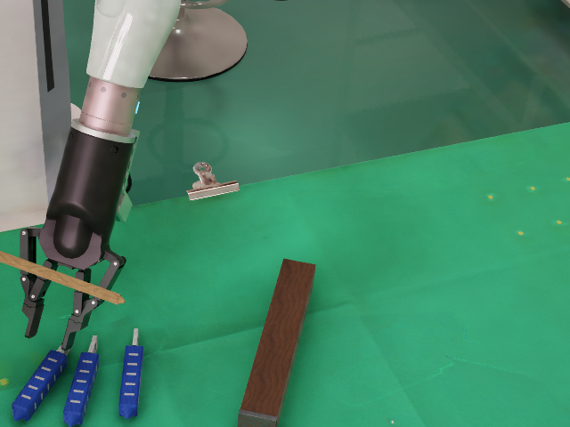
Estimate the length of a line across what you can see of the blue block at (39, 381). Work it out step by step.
Actual size ≈ 2.7 cm
Edge pixels: (32, 376), (50, 389)
Size in the image = √((50 - 32)² + (389 - 376)²) = 22 px
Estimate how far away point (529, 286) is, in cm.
154.1
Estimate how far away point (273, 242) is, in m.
1.566
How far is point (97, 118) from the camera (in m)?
1.237
